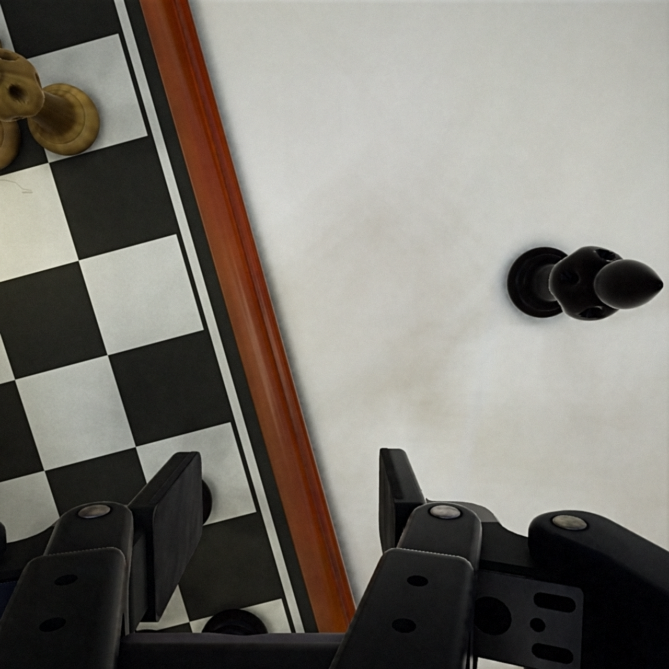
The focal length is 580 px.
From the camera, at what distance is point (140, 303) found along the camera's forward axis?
0.23 metres

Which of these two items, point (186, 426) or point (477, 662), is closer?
point (477, 662)

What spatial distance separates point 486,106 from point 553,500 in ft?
0.56

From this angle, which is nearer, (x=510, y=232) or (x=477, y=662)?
(x=477, y=662)

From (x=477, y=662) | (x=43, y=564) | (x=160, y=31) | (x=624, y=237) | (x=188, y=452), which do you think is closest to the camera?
(x=43, y=564)

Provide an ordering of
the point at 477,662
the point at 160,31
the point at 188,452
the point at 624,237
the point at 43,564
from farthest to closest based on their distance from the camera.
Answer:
the point at 624,237 > the point at 160,31 > the point at 188,452 > the point at 477,662 > the point at 43,564

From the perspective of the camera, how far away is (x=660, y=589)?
2.79 inches

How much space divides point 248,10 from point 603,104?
0.495 ft

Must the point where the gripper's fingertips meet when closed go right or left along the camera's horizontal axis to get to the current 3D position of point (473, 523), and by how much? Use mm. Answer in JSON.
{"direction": "right", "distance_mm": 33}

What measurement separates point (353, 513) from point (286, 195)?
0.14 m

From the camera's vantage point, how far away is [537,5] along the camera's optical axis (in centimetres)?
23.4

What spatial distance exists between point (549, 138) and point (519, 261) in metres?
0.05

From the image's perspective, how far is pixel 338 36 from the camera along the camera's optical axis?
9.29 inches

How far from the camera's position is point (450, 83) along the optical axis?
0.24 metres

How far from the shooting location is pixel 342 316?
24.7 centimetres

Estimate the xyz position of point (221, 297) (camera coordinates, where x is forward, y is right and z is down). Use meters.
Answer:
(0.233, -0.046, -0.015)

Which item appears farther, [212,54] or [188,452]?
[212,54]

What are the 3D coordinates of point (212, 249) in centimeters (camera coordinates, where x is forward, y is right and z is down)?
(23.1, -4.9, -3.4)

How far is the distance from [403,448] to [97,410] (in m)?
0.13

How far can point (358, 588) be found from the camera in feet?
0.85

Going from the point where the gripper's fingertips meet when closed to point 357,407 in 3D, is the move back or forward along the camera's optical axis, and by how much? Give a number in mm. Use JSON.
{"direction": "forward", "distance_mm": 108}

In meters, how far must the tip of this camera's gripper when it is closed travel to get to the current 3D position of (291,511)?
0.10

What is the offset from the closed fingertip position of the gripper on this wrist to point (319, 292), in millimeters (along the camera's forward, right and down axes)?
(103, 4, -56)

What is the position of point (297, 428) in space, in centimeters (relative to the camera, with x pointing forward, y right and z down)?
(24.4, -1.6, 4.0)

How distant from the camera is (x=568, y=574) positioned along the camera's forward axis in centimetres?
8.3

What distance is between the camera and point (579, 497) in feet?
0.84

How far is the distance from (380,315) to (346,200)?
50 mm
